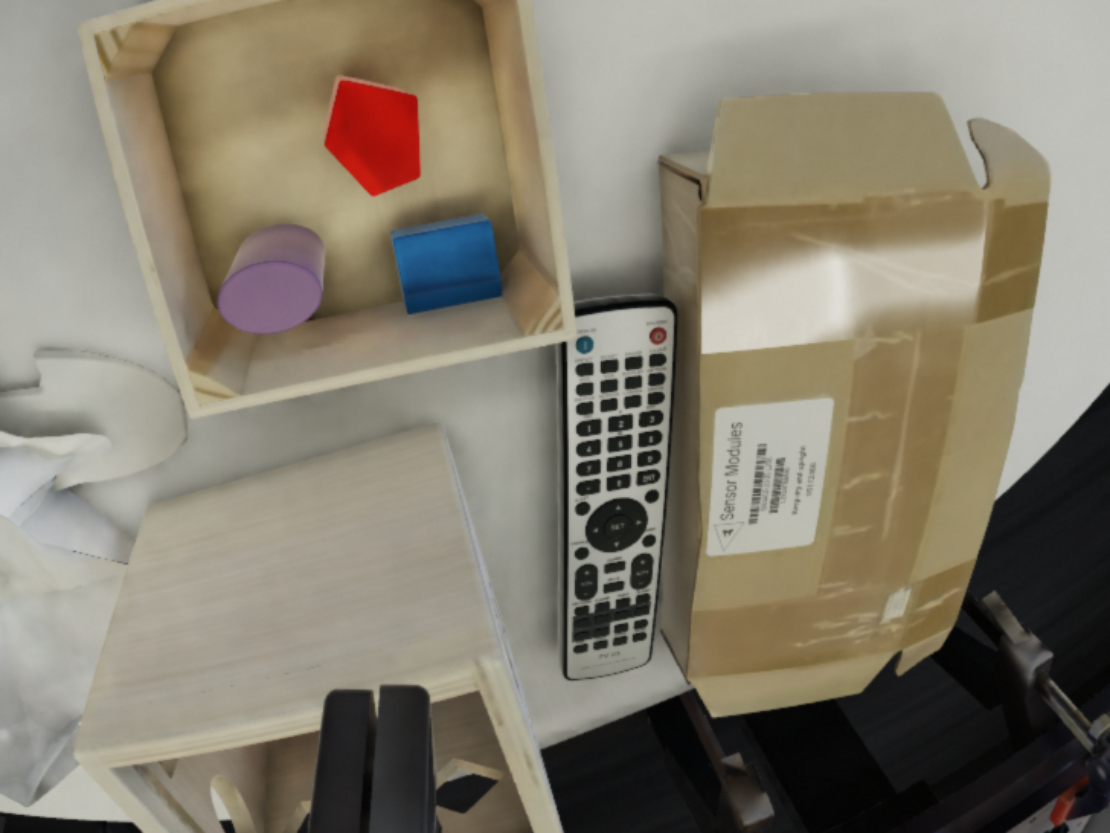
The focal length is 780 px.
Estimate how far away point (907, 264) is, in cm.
25.9
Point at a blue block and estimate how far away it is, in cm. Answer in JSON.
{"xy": [471, 270], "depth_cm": 28.3}
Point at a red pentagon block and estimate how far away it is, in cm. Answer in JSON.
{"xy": [378, 147], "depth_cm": 22.6}
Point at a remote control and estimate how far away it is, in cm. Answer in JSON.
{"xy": [618, 447], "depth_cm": 32.3}
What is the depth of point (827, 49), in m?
0.286
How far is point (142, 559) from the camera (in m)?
0.291
